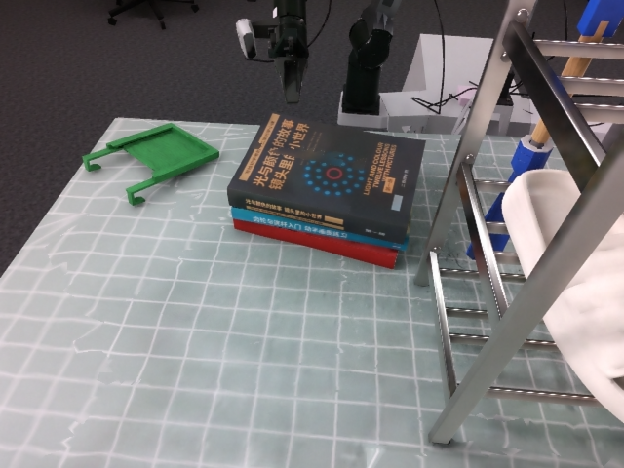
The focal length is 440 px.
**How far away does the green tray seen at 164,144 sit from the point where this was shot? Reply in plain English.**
Relative to the camera, the green tray seen at 164,144 sits at a depth of 833 millimetres.

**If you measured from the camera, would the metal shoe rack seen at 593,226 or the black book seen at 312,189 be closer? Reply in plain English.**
Weighing the metal shoe rack seen at 593,226 against the black book seen at 312,189 for camera distance, the nearer is the metal shoe rack.

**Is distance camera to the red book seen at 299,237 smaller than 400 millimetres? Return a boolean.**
False

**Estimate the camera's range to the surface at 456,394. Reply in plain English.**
The camera is separated from the surface at 456,394 by 398 millimetres.

